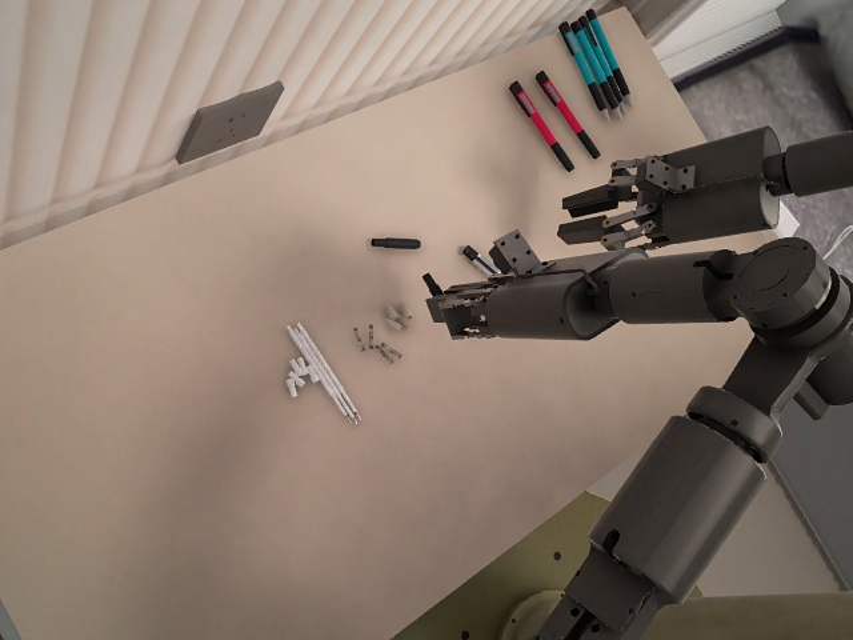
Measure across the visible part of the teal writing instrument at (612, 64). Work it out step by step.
True size ≈ 13.1 cm
Edges: (588, 9), (631, 106)
Size in the image = √((631 − 588)² + (106 − 9)²) = 106 px
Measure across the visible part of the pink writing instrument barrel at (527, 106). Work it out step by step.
True size ≈ 8.2 cm
Edges: (512, 82), (551, 143)
Size in the image = √((551 − 512)² + (143 − 82)²) = 72 px
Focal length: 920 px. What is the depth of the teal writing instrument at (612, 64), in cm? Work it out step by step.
Depth = focal length × true size / size in the image = 920 × 13.1 / 106 = 113.7 cm
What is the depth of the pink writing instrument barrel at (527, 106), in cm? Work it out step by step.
Depth = focal length × true size / size in the image = 920 × 8.2 / 72 = 104.8 cm
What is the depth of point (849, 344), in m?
0.552
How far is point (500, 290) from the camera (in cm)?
72.4
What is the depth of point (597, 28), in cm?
112.2
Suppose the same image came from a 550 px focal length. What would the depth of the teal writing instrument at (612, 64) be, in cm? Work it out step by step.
Depth = focal length × true size / size in the image = 550 × 13.1 / 106 = 68.0 cm
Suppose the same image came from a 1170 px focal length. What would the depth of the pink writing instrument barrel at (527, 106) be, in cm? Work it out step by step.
Depth = focal length × true size / size in the image = 1170 × 8.2 / 72 = 133.2 cm
